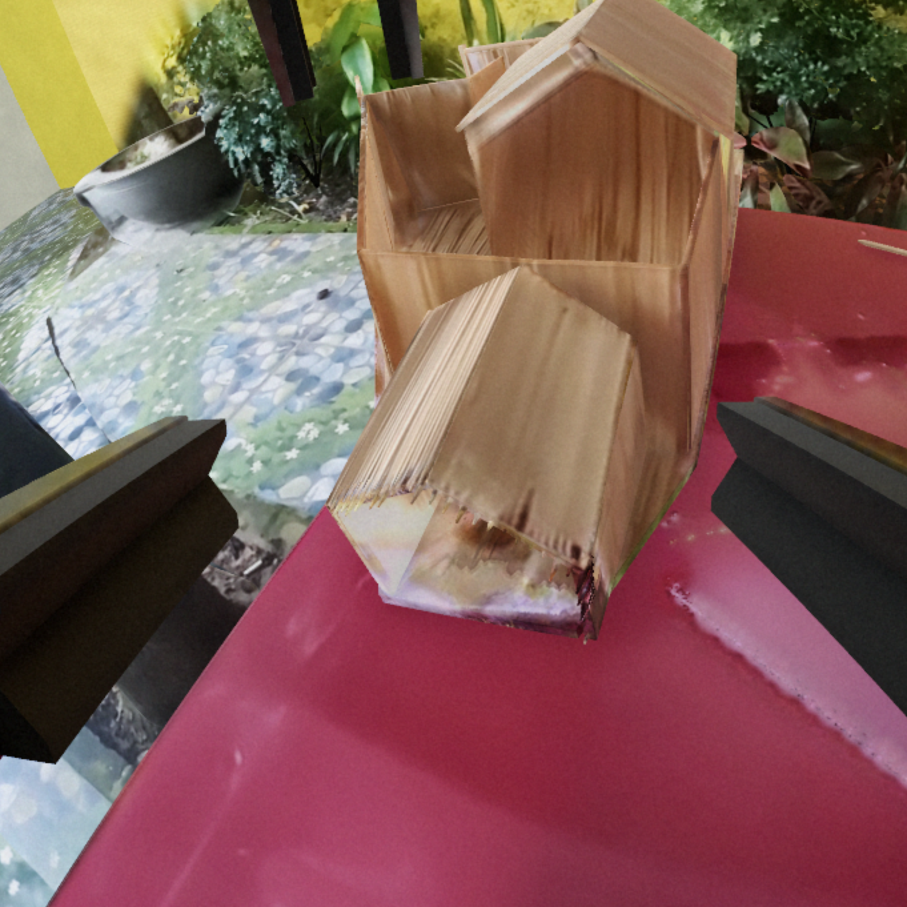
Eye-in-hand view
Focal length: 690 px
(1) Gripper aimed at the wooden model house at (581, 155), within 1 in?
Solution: no
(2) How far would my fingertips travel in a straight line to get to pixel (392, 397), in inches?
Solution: 1.3
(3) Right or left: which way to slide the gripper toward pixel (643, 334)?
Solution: right
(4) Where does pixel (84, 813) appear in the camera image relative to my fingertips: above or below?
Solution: below
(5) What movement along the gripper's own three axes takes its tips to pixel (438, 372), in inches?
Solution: left by 0.3, then up by 0.4, then forward by 0.7
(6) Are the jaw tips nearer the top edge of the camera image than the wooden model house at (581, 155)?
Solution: no
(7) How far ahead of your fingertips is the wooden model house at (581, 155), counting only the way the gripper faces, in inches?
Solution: 4.4
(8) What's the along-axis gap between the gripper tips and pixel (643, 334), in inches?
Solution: 1.4
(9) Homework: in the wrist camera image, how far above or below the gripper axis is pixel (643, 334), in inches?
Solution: up by 0.7
